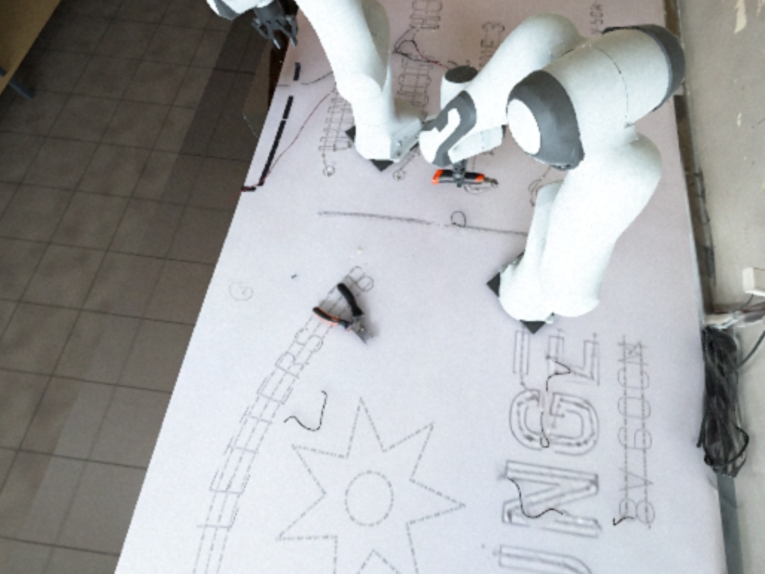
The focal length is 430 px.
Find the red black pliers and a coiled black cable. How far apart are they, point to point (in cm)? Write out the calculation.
Red black pliers: pixel (357, 313), depth ~ 104.8 cm
Coiled black cable: pixel (718, 397), depth ~ 97.6 cm
Gap in the image plane ~ 85.6 cm
Depth gap = 104.8 - 97.6 = 7.2 cm
Distance = sqrt(gap in the image plane**2 + depth gap**2) = sqrt(85.6**2 + 7.2**2) = 85.9 cm
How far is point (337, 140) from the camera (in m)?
1.28
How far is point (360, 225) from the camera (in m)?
1.16
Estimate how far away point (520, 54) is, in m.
0.54
